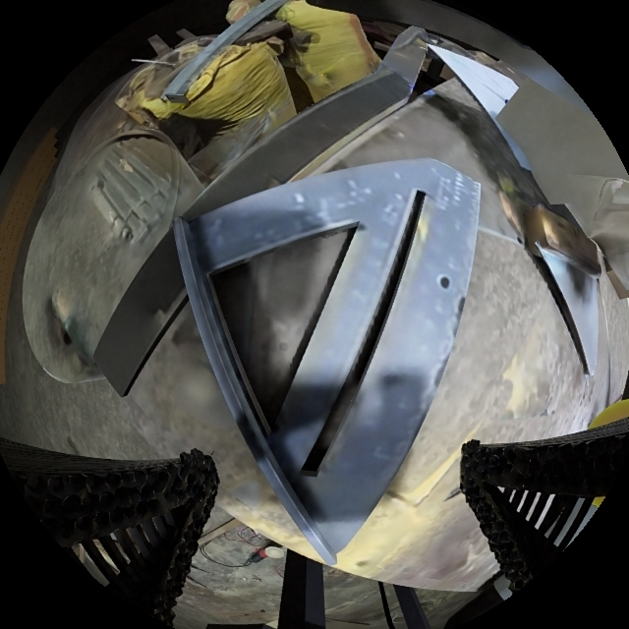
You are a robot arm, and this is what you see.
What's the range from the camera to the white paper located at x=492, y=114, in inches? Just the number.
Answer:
4.7
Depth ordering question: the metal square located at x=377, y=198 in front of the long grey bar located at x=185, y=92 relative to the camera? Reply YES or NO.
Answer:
YES.
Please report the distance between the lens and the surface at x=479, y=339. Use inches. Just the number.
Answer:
4.0
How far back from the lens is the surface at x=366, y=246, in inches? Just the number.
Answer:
3.8
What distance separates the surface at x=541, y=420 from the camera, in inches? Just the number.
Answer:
3.8
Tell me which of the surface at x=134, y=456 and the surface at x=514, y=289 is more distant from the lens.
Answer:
surface at x=134, y=456
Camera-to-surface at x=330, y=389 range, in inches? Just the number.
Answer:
3.5
